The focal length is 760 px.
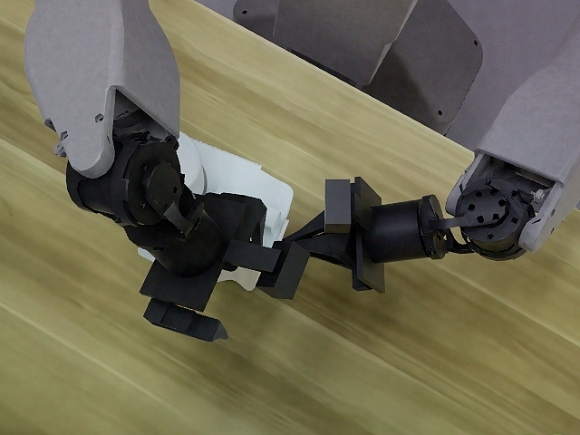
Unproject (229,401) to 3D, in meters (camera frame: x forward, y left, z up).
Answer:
(0.865, 0.068, -0.210)

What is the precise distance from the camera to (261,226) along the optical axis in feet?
2.30

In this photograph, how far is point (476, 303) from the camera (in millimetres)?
938

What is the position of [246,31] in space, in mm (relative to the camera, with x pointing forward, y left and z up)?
(1032, 60, 253)

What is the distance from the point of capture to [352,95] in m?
1.02

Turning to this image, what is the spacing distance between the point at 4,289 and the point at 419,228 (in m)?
0.49

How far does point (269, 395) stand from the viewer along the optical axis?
0.87 meters

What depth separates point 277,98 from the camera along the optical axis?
1.00m

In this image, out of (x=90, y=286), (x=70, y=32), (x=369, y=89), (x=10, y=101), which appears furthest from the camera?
(x=369, y=89)

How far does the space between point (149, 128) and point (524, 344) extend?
21.84 inches

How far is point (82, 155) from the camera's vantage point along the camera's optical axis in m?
0.52

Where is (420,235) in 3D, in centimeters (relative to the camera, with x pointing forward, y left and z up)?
(70.8, -12.1, -1.6)

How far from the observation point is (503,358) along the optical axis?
0.92 meters

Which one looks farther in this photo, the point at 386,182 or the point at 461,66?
the point at 461,66

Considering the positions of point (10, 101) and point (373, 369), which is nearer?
point (373, 369)

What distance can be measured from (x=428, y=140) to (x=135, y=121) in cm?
48.8

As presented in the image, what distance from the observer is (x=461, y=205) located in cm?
68.2

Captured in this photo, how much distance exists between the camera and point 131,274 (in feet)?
2.96

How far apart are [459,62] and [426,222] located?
34.14 inches

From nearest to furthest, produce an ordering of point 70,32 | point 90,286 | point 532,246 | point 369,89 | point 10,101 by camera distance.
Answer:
point 70,32 → point 532,246 → point 90,286 → point 10,101 → point 369,89

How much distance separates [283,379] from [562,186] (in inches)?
15.28

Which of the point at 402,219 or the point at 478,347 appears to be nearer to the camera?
the point at 402,219

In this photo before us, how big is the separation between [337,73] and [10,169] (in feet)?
1.68
